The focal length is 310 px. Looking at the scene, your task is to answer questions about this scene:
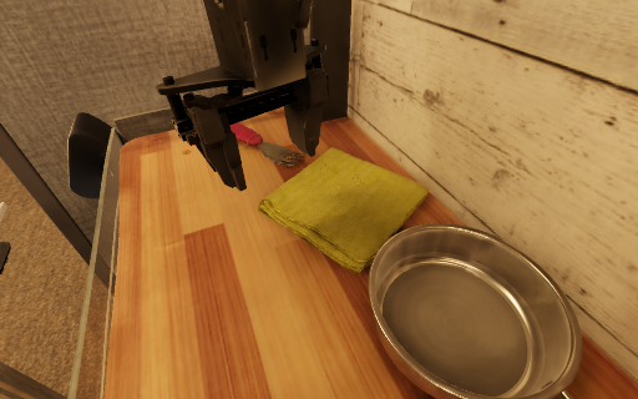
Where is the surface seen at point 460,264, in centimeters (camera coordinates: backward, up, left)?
(-20.3, -4.3, -9.3)

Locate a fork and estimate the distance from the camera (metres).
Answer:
[239, 130], 0.320 metres

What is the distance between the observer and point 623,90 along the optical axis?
4.96 inches

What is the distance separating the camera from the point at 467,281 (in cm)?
19.6

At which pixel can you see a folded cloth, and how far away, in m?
(350,227), 0.224 m

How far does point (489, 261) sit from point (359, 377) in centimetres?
10.5

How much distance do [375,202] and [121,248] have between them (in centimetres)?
19.2

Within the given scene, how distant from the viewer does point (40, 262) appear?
0.883 m

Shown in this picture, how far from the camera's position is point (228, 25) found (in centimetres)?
13.8

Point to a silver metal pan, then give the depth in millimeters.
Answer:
[459, 313], 181 millimeters

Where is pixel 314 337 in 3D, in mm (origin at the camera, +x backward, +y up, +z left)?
(-174, -78, 2)

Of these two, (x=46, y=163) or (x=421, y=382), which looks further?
(x=46, y=163)

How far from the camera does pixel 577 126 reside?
0.476ft

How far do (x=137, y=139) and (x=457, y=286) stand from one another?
34.5cm

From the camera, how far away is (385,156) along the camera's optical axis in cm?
30.3

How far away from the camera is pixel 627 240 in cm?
14.0

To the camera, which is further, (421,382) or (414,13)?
(414,13)

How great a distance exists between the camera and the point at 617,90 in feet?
0.419

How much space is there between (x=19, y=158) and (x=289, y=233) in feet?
1.061

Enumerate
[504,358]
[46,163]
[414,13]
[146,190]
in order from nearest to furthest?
[504,358] < [414,13] < [146,190] < [46,163]
